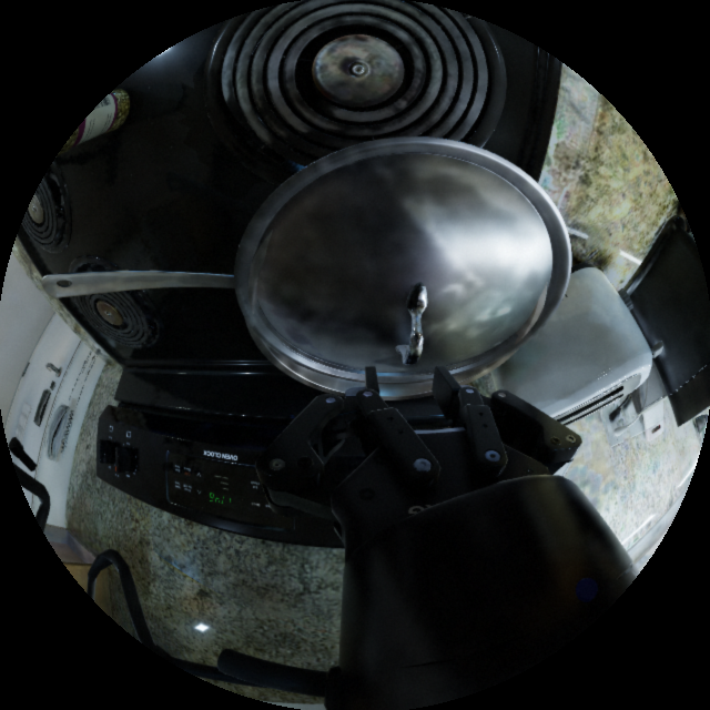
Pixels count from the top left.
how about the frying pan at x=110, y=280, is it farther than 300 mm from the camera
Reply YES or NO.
NO
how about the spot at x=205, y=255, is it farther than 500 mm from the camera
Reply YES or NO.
NO
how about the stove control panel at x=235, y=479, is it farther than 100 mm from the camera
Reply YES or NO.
YES
